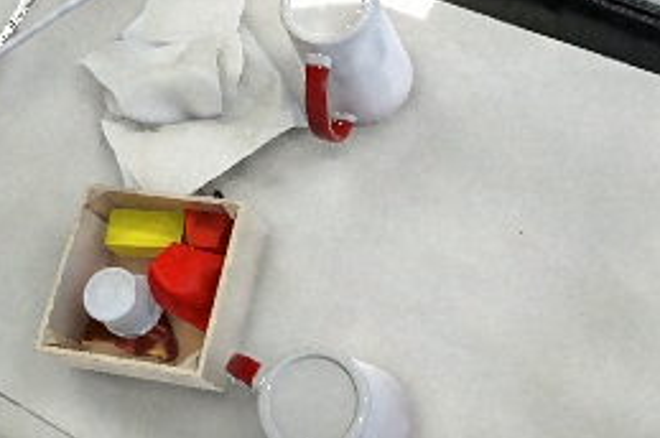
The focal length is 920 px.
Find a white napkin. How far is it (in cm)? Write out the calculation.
Position in the image: (207, 95)
Edge pixels: (102, 123), (262, 50)
Span in pixels = √((262 - 102)² + (123 - 50)²) = 176 px
Actual span ≈ 15.1 cm
Depth = focal length × actual span / span in pixels = 920 × 15.1 / 176 = 78.9 cm
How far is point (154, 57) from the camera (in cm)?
79.3
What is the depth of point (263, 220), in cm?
74.0
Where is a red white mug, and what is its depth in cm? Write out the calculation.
Position in the image: (352, 95)
Edge pixels: (298, 61), (397, 36)
Span in pixels = √((397 - 298)² + (61 - 36)²) = 102 px
Actual span ≈ 7.9 cm
Depth = focal length × actual span / span in pixels = 920 × 7.9 / 102 = 71.3 cm
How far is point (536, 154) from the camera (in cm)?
72.1
